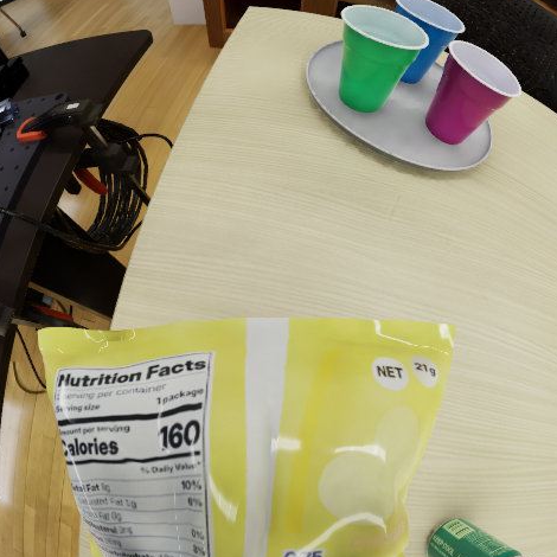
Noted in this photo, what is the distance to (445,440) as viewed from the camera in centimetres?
26.2

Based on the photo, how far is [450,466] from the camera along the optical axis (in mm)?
254

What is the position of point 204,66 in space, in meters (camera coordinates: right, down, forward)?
(-0.331, -1.044, 1.361)

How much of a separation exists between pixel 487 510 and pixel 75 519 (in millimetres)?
1210

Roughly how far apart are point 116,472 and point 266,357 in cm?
4.7

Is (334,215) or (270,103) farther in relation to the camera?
(270,103)

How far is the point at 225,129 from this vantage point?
352mm

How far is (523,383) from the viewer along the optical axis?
0.284 meters

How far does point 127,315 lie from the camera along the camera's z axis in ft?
0.920

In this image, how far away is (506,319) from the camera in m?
0.305

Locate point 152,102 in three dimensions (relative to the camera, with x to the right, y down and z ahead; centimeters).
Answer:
(-53.9, -81.7, 127.7)

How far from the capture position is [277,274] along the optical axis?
300 mm

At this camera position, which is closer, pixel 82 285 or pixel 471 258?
pixel 471 258

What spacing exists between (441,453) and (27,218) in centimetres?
43.6

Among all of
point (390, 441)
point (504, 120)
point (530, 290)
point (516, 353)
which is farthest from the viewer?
point (504, 120)

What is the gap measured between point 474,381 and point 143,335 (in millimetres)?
317

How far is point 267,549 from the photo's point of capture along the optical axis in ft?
0.180

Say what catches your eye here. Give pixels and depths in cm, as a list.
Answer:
- green plastic cup (364, 50): 27.4 cm
- yellow snack bag (289, 447): 6.7 cm
- purple plastic cup (447, 120): 33.1 cm
